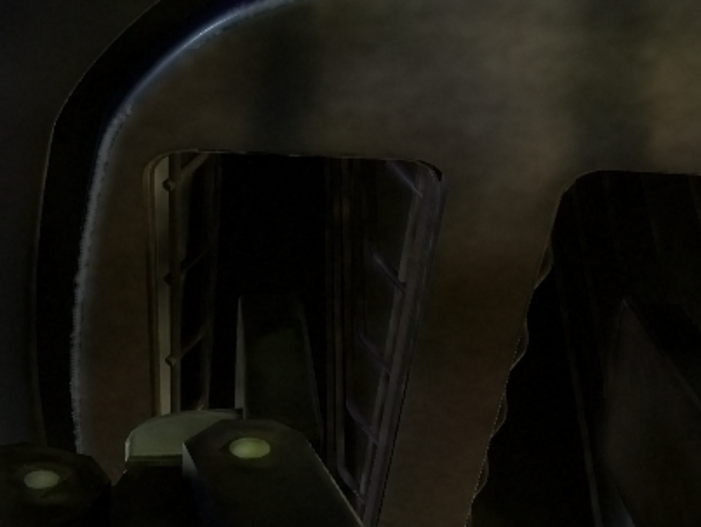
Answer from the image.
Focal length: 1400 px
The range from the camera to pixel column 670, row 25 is 15.9 cm.
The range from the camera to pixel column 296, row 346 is 15.3 cm.
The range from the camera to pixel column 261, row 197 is 35.1 cm.
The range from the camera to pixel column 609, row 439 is 17.5 cm.
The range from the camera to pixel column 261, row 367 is 14.7 cm.
